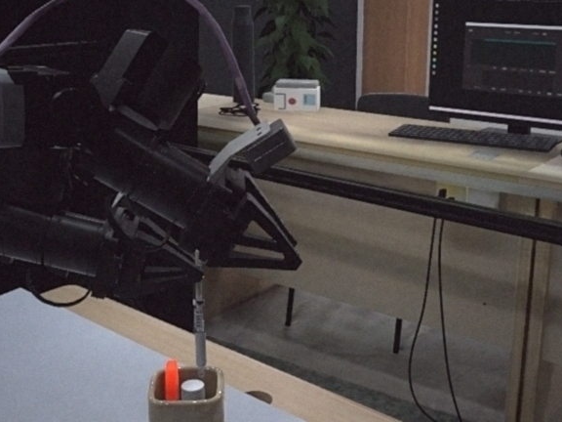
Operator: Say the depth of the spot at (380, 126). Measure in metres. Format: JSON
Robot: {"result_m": 2.39}
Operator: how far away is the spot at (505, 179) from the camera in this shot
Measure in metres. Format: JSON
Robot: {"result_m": 1.84}
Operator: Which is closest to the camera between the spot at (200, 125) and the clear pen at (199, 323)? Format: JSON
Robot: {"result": "clear pen at (199, 323)"}
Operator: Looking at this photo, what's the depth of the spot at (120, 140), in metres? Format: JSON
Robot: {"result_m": 0.66}
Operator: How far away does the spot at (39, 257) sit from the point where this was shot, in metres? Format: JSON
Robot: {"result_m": 0.80}
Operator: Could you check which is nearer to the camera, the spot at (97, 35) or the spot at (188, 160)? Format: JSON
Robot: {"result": "spot at (188, 160)"}
